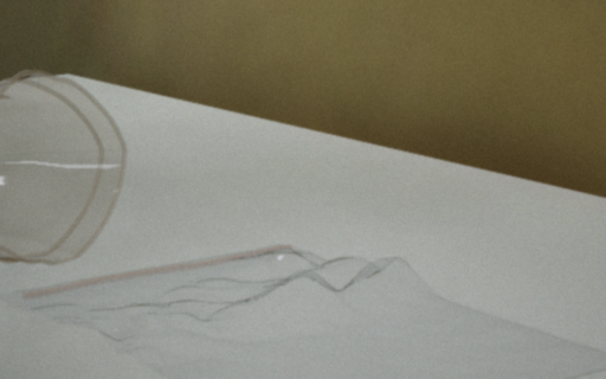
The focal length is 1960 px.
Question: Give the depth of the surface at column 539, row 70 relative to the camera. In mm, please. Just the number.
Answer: 671

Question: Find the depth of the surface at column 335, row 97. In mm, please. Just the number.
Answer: 764

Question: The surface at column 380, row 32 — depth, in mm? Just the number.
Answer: 736

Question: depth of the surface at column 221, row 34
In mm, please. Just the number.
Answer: 820

